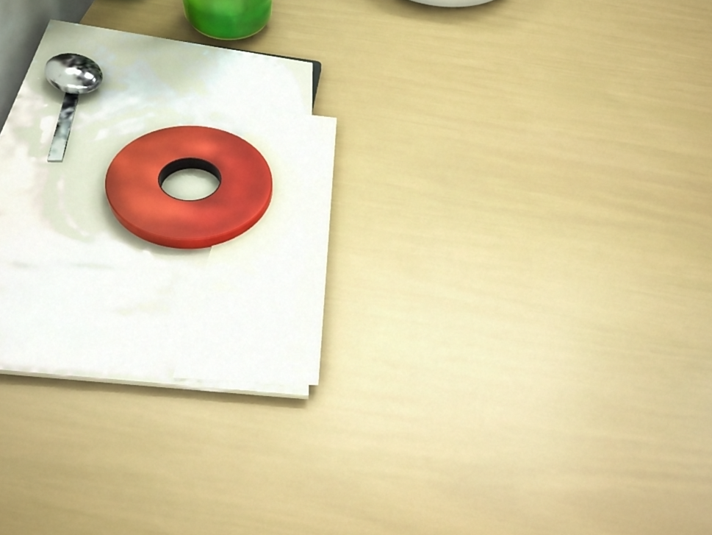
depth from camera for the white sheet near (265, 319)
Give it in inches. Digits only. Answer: 16.9
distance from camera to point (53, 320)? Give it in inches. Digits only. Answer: 16.7
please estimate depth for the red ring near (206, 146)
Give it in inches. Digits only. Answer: 19.7
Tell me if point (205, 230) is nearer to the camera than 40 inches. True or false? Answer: True.
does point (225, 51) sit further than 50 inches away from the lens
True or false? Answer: False.
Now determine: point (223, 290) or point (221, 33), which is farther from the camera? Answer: point (221, 33)
